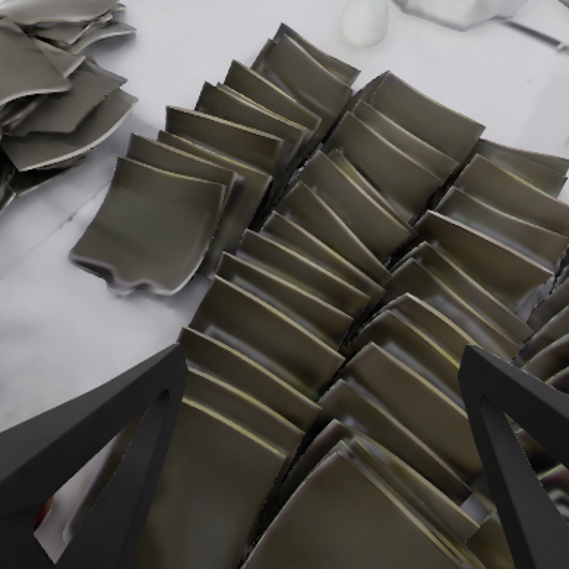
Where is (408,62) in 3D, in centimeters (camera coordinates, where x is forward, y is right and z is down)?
(48.7, 18.1, -32.6)

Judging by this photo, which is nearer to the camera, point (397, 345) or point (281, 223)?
point (397, 345)

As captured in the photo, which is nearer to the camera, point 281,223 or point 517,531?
point 517,531

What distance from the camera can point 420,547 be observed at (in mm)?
259

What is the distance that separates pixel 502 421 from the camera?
3.70 inches

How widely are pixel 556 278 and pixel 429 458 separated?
25.5cm

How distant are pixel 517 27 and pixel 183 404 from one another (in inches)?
28.54

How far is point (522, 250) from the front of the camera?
0.354 meters

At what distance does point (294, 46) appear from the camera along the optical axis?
0.408 metres

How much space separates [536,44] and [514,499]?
69.7 cm

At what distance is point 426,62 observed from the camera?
48.9 cm

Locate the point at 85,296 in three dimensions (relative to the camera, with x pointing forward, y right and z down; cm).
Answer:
(34.8, -19.6, 1.0)

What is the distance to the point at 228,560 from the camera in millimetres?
276

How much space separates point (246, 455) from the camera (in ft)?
0.931

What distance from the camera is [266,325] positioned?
0.988 ft

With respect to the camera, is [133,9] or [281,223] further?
[133,9]

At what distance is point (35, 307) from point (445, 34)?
2.166ft
